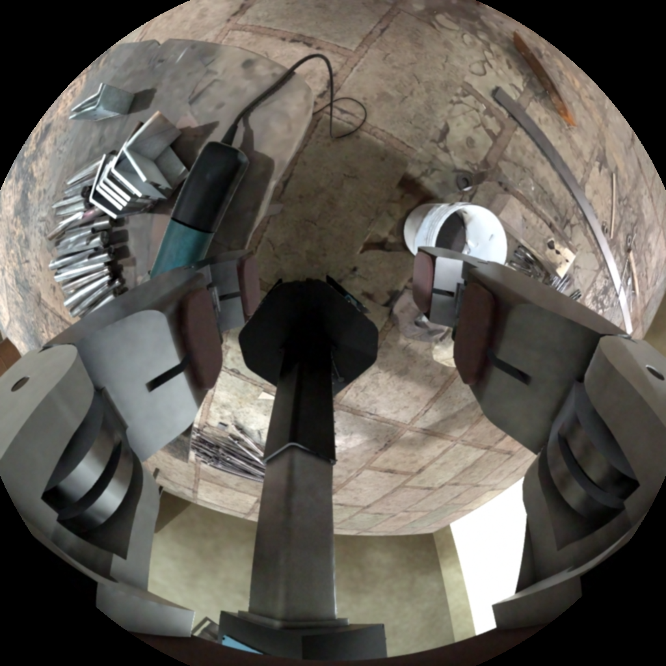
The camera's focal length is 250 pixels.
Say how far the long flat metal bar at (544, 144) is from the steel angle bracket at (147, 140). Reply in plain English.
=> About 66.0 in apart.
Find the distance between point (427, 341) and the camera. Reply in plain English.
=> That's 49.6 in.
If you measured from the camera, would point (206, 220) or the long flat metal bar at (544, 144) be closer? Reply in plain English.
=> The nearer one is point (206, 220).
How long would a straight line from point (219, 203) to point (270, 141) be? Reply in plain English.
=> About 4.3 in apart.
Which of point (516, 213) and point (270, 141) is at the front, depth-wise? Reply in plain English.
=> Point (270, 141) is closest.
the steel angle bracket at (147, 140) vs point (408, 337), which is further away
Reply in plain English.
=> The more distant is point (408, 337).
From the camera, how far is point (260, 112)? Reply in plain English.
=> The camera is 8.8 in from point (260, 112).
